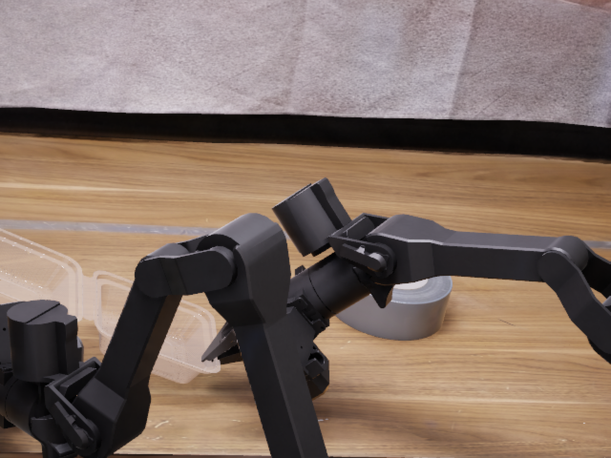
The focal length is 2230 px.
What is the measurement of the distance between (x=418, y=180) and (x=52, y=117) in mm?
487

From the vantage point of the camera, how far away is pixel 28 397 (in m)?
2.102

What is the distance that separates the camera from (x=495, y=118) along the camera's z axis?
2.983 m

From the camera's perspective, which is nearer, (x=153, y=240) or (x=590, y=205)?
(x=153, y=240)

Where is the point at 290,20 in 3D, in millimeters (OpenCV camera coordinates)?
(-19, -265, 2831)

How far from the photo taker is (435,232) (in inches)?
88.54

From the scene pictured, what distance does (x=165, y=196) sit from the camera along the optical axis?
2762mm

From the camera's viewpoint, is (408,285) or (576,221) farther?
(576,221)

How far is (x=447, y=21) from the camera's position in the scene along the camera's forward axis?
289.2 centimetres

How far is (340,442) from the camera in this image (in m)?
2.348

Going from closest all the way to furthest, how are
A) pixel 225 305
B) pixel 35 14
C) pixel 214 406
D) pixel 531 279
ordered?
pixel 225 305, pixel 531 279, pixel 214 406, pixel 35 14

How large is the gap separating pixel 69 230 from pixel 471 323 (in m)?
0.487

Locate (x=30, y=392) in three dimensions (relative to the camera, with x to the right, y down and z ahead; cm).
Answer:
(-26.0, 15.4, 210.5)

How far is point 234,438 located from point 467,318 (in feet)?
1.417

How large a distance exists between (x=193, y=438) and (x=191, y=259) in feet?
1.391

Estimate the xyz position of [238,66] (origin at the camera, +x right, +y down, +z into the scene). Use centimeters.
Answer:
(-8.6, -20.8, 284.6)

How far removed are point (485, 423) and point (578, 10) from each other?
2.389 feet

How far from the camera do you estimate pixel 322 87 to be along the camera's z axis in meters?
2.895

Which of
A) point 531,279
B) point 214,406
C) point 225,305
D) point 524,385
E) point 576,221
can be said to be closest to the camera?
point 225,305

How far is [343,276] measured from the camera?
2.286 m

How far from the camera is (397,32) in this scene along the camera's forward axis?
2879 millimetres

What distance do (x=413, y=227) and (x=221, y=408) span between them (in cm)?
29.4

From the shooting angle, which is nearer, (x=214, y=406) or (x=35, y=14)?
(x=214, y=406)
